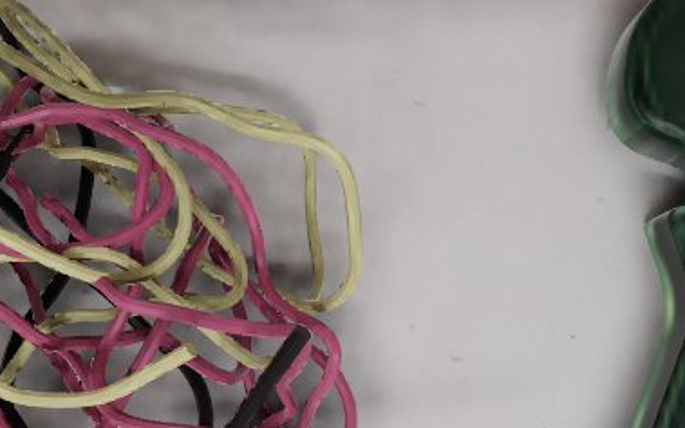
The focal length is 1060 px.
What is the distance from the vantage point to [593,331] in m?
0.260

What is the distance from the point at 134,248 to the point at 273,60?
0.075 metres

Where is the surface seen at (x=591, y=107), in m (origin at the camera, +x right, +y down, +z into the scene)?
(0.064, -0.027, 0.269)

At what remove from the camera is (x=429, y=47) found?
0.271 metres

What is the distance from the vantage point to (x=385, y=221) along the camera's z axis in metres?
0.264

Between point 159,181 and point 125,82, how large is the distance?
0.057 metres

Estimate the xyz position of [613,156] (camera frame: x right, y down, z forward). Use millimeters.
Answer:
(69, -15, 267)

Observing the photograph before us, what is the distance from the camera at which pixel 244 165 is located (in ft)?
0.870

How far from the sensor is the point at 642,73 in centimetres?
24.7

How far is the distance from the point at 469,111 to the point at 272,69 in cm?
5.1

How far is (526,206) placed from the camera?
265mm

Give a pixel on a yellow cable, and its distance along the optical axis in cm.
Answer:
(152, 98), 20.0 cm

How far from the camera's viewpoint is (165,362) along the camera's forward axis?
0.186m

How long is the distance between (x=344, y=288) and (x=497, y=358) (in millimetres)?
56

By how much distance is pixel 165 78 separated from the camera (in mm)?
268
